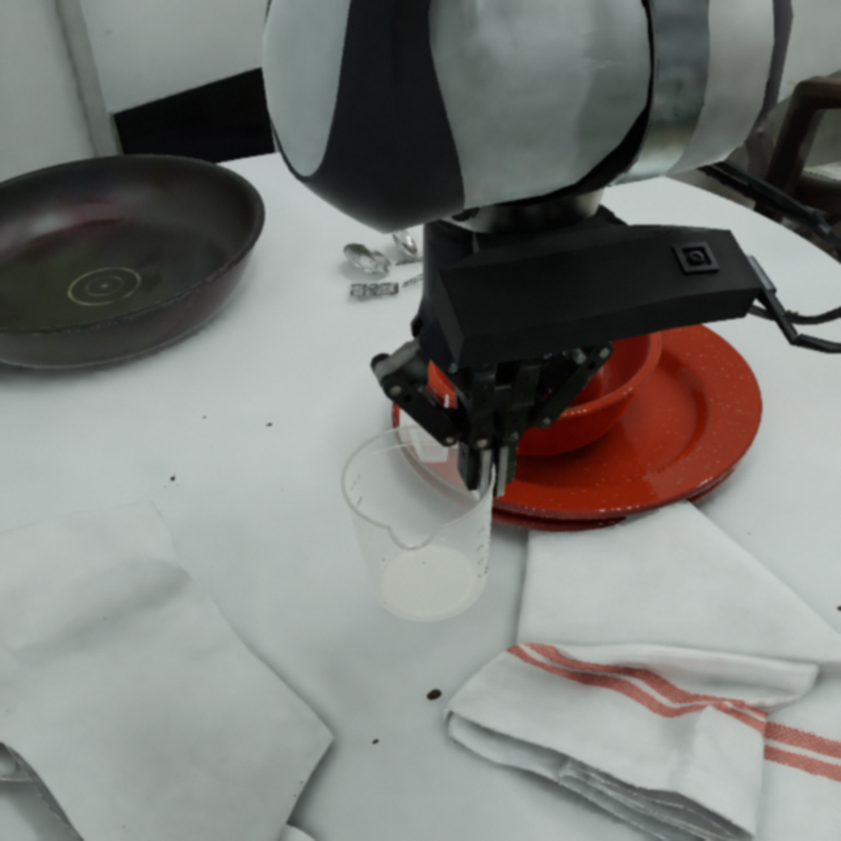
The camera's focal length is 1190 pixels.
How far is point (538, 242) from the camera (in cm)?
50.7
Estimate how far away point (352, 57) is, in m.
0.347
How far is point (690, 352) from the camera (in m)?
0.885
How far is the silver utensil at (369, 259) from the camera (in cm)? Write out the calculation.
Actual size ≈ 4.7 cm
Edges: (344, 247), (391, 270)
Size in the image = √((391 - 344)² + (270 - 247)²) = 52 px
Distance = focal length × actual size / size in the image = 1190 × 4.7 / 52 = 107.6 cm
